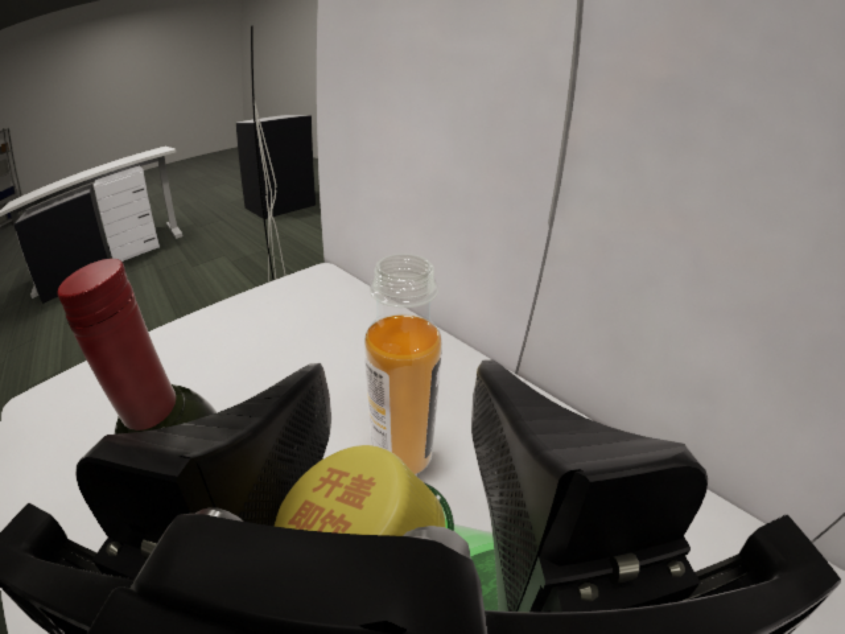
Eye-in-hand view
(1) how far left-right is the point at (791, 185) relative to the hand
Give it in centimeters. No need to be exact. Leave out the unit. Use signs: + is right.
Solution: +26
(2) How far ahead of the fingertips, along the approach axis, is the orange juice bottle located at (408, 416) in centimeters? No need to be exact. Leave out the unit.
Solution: 13
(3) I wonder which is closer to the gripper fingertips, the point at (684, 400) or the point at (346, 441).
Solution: point at (346, 441)
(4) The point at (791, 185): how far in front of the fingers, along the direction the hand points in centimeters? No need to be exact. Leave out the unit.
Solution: 8
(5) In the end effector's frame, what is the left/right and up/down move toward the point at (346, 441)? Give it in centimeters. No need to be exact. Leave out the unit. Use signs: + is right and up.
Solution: [-6, -16]
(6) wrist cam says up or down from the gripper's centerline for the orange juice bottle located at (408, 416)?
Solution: down
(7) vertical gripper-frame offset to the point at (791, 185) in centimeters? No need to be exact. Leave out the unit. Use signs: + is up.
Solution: +9
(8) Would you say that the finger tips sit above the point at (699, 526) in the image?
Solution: yes
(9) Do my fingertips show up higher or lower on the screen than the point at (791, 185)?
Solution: lower
